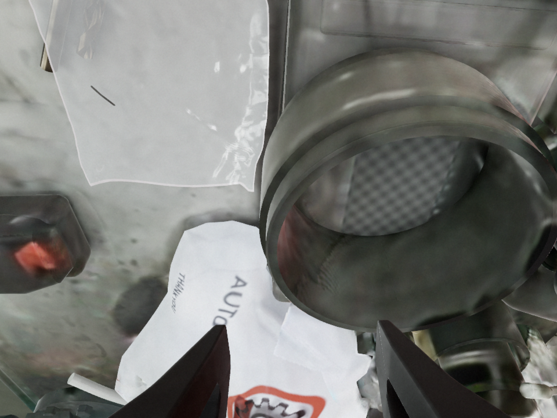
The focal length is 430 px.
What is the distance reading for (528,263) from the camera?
6.84 inches

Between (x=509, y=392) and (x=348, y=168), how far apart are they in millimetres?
188

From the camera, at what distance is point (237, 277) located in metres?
0.293

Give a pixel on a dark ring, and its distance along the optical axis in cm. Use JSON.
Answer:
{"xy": [381, 89], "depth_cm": 14.6}

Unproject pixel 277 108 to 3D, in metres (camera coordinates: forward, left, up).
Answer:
(0.253, 0.000, 0.060)

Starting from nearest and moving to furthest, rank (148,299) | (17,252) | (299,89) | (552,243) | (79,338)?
1. (552,243)
2. (299,89)
3. (17,252)
4. (148,299)
5. (79,338)

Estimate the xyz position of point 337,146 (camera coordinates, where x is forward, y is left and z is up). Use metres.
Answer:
(0.138, -0.020, 0.020)

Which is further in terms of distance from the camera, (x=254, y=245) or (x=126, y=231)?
(x=126, y=231)

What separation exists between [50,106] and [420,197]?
21.8cm

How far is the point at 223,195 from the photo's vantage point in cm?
29.6

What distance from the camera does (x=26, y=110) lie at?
0.256 m

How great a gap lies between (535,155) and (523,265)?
0.061m

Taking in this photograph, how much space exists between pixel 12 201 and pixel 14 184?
1.3cm

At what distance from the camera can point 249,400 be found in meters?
0.298

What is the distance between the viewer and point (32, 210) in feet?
0.910

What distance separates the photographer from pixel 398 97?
0.139 m

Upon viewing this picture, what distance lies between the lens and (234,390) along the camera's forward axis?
0.986ft

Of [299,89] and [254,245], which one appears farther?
[254,245]

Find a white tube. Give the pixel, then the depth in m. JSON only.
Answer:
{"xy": [98, 391], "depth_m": 0.441}
